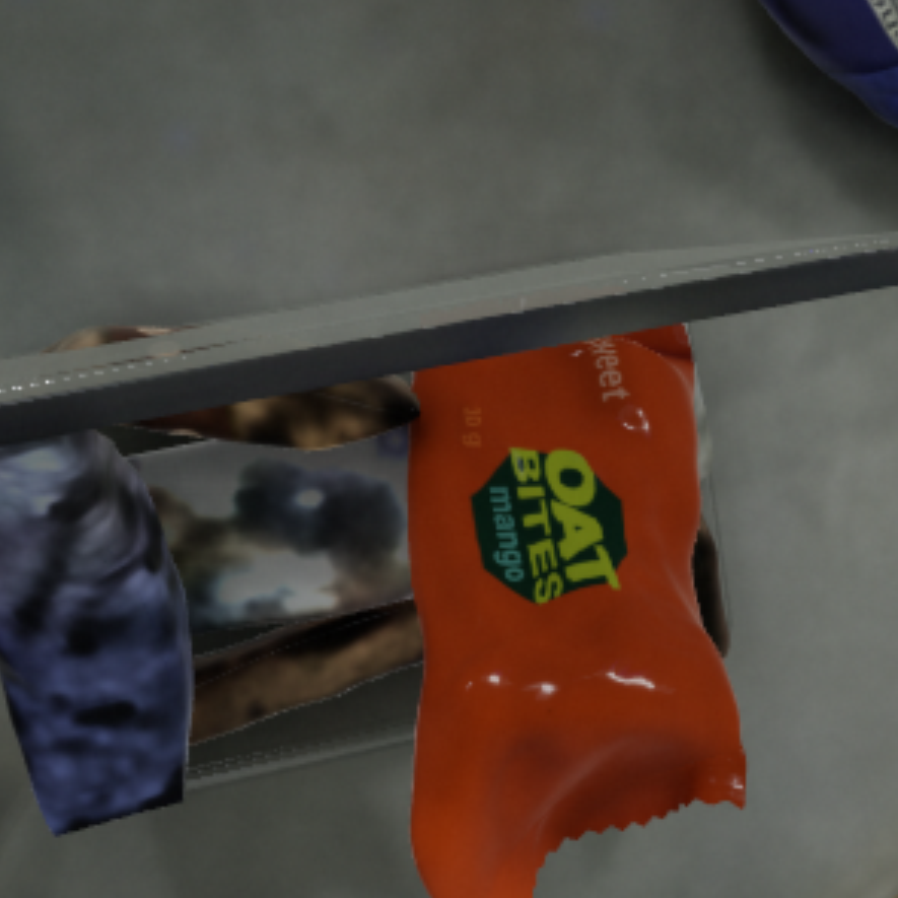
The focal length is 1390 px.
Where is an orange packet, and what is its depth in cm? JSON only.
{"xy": [564, 598], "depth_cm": 20.7}
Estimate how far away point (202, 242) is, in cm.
25.6
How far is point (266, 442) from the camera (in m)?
0.22
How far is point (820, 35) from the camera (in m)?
0.25
